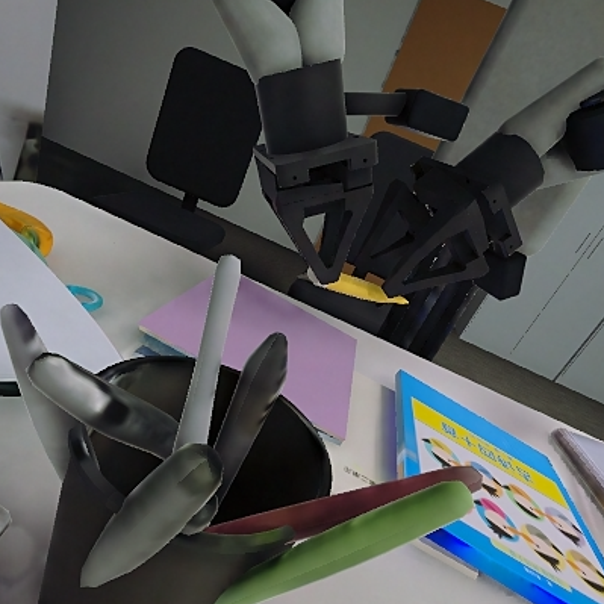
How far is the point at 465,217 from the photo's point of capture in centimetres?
32.8

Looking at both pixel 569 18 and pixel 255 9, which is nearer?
pixel 255 9

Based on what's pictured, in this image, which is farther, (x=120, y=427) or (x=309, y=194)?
(x=309, y=194)

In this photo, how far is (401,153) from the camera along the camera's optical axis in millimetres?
1831

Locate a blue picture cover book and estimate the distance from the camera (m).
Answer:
(529, 498), 0.339 m

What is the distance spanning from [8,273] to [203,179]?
1.70m

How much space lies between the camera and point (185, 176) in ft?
6.18

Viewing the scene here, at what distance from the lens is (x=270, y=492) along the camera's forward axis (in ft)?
0.55

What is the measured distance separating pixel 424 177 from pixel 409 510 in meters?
0.33

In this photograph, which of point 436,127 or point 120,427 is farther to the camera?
point 436,127

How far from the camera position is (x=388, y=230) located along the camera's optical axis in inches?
73.67

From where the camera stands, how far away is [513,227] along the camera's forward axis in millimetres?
345

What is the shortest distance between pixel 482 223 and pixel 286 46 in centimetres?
17.8

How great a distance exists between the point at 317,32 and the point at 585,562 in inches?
15.36

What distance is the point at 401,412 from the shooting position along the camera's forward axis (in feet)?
1.18

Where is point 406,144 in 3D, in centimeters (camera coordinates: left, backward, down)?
(-39.3, -182.5, -59.1)

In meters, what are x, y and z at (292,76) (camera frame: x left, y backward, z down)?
(0.008, -0.278, -0.130)

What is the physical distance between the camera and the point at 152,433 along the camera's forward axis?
11.9 cm

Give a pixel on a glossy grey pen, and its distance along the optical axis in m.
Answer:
(87, 391), 0.100 m

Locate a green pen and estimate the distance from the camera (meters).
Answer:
(392, 524), 0.083 meters
